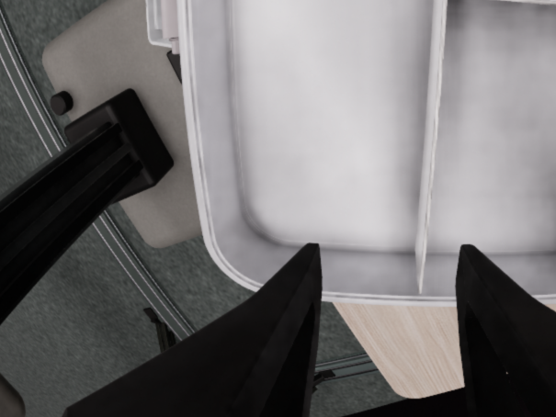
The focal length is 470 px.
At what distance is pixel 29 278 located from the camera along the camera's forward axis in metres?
0.498

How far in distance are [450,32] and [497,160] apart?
0.050 meters

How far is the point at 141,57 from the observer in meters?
0.745

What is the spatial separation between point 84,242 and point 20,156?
0.297m

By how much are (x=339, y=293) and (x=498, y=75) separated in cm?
9.5

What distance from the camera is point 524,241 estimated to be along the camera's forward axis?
0.169 m

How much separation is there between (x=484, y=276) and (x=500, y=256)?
3.92 inches

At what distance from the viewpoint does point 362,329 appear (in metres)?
0.352

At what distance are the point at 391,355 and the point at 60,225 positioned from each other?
17.39 inches

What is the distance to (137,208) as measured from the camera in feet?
2.988

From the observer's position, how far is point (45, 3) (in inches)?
37.19

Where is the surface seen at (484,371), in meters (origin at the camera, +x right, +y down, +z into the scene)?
(0.042, 0.037, 0.091)

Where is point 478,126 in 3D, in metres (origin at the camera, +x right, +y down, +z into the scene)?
(0.069, -0.027, 0.150)

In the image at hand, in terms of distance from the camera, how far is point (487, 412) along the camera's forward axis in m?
0.086

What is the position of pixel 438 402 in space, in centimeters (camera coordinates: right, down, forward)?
(44.1, 59.6, 126.8)

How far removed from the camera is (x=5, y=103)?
3.671 feet

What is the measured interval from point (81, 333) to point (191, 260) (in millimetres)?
656

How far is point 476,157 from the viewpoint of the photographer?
15.6 cm
